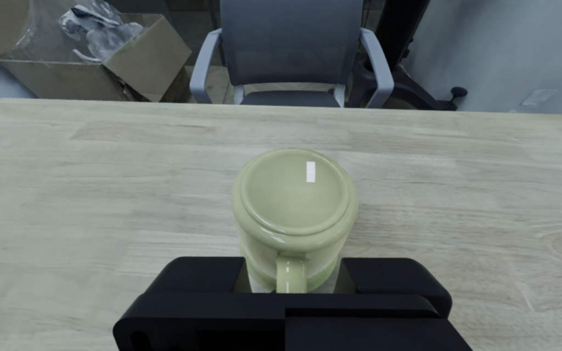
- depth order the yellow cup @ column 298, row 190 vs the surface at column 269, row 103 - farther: surface at column 269, row 103
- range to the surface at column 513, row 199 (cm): 25.6
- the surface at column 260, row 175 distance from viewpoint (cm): 12.9
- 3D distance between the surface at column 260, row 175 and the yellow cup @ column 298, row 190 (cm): 2.8
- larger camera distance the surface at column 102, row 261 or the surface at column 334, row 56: surface at column 334, row 56
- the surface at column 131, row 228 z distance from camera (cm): 24.3
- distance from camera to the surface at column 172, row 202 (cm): 26.3
